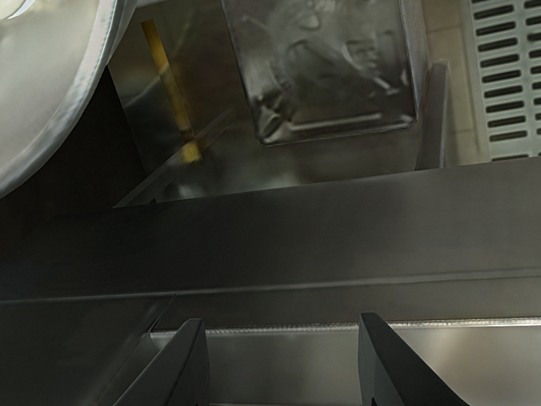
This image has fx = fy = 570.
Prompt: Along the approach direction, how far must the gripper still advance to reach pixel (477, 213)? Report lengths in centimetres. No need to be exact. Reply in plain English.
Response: The remaining forward travel before the fingers are even with pixel (477, 213) is 34 cm.

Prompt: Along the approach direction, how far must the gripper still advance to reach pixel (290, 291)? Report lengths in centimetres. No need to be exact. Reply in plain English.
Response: The remaining forward travel before the fingers are even with pixel (290, 291) is 28 cm.

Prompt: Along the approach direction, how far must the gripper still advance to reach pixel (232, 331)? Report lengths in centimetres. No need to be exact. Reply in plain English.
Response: The remaining forward travel before the fingers are even with pixel (232, 331) is 24 cm.

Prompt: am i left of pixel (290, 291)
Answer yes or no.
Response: yes

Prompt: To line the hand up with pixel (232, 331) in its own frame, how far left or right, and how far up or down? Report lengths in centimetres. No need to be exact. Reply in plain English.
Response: The in-plane displacement from the gripper axis to pixel (232, 331) amounts to 3 cm to the left and 23 cm down.

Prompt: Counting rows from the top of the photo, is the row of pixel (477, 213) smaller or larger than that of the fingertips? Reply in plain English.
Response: The row number is smaller for pixel (477, 213).

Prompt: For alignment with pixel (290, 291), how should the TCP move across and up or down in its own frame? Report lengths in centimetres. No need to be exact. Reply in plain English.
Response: In the gripper's frame, pointing the fingers straight at pixel (290, 291) calls for a shift of 2 cm to the right and 22 cm down.

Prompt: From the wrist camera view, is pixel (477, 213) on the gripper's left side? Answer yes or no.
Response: no

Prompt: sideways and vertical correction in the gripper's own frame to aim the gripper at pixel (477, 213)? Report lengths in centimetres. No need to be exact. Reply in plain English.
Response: The sideways and vertical offset from the gripper's axis to pixel (477, 213) is 18 cm to the right and 18 cm down.

